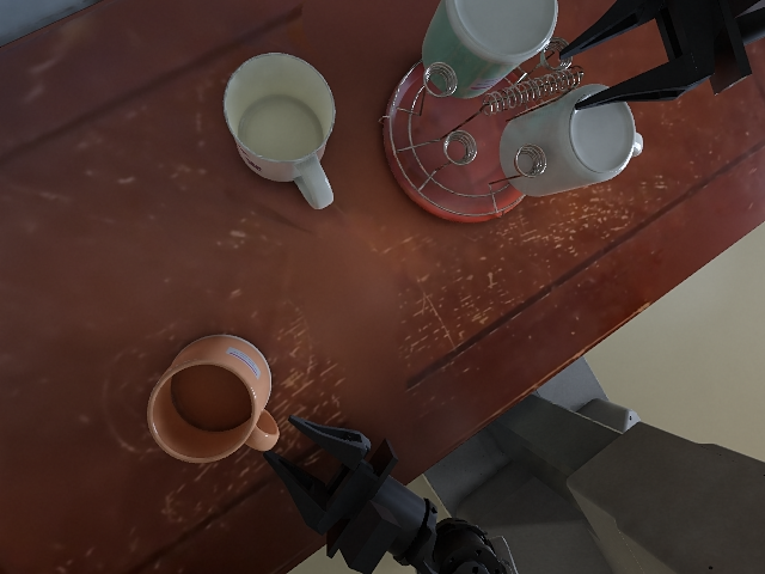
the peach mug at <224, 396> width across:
116mm
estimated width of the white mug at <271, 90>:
86mm
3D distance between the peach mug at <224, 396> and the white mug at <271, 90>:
303mm
